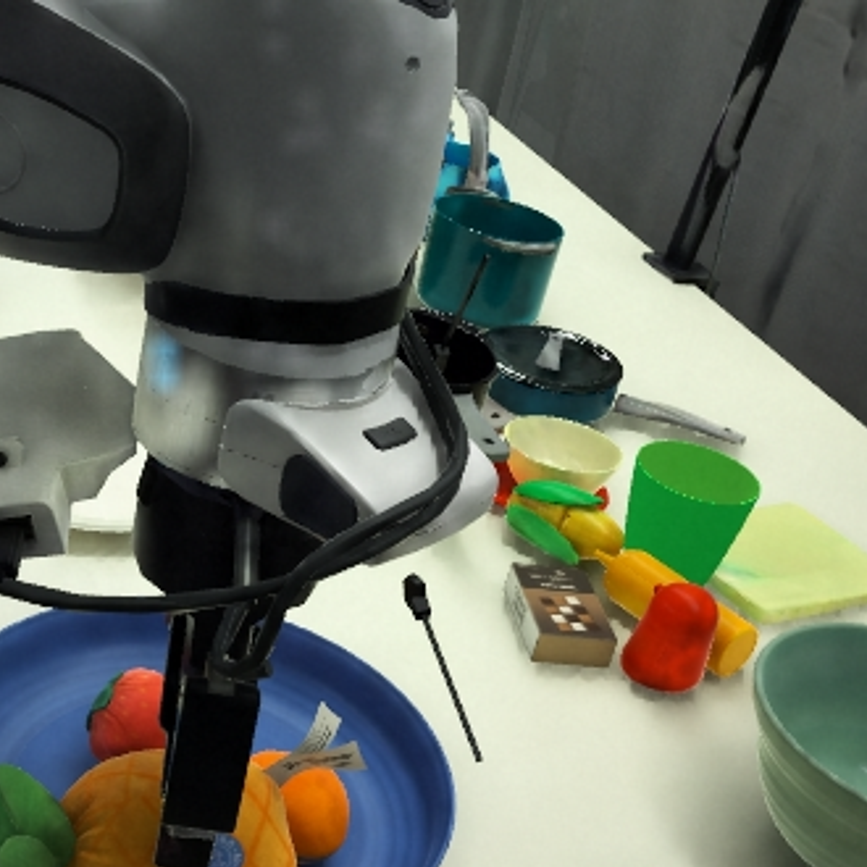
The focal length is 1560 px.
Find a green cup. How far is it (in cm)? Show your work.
Position in the image: (684, 476)
Edges: (630, 481), (737, 533)
Apparent size = sqrt((737 - 630)^2 + (533 - 481)^2) = 119 px
Real size: about 7.0 cm
Depth = focal length * real size / apparent size = 1560 * 7.0 / 119 = 91.8 cm
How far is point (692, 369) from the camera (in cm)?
130.9
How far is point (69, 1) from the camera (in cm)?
48.4
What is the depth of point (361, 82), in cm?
45.4
